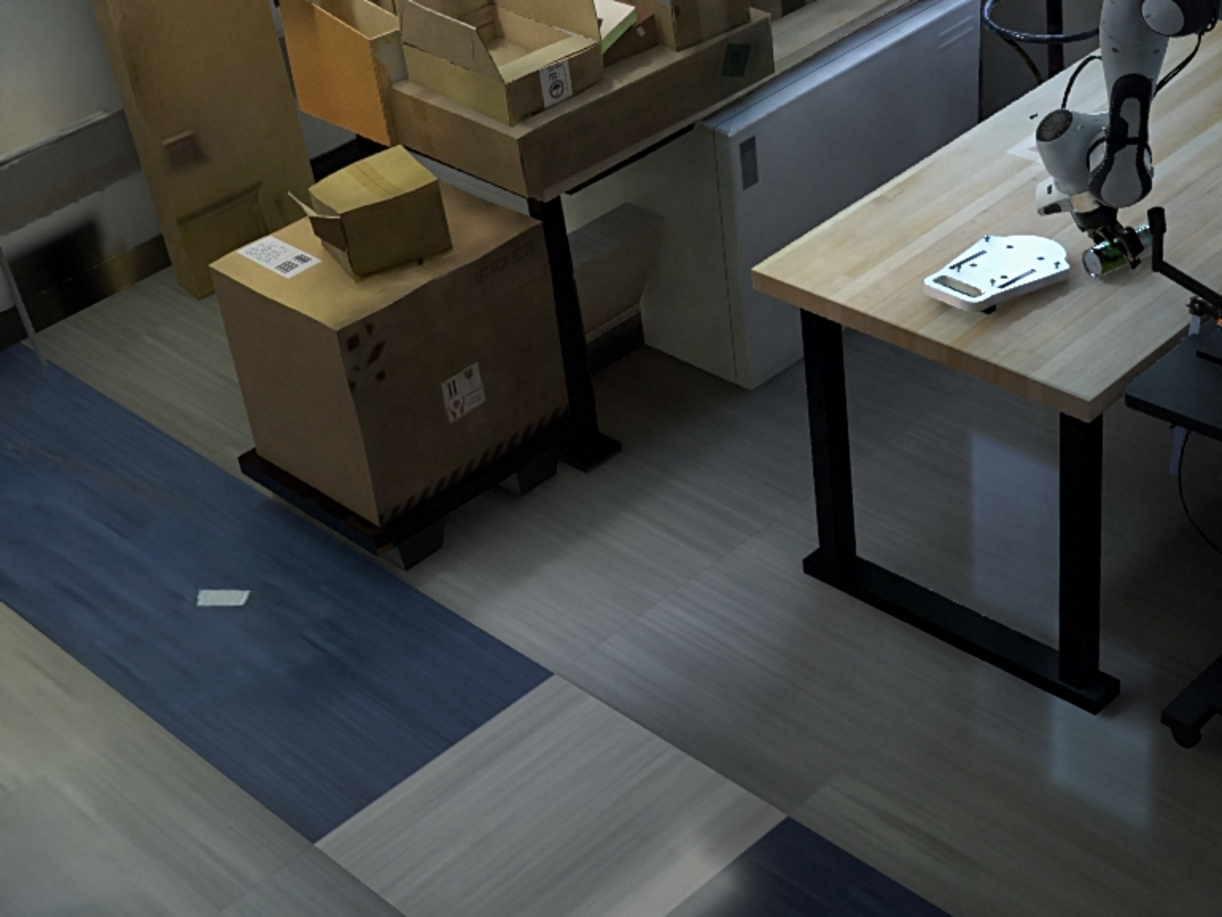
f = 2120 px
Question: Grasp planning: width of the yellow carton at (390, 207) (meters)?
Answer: About 0.26 meters

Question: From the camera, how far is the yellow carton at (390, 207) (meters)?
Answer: About 4.22 meters

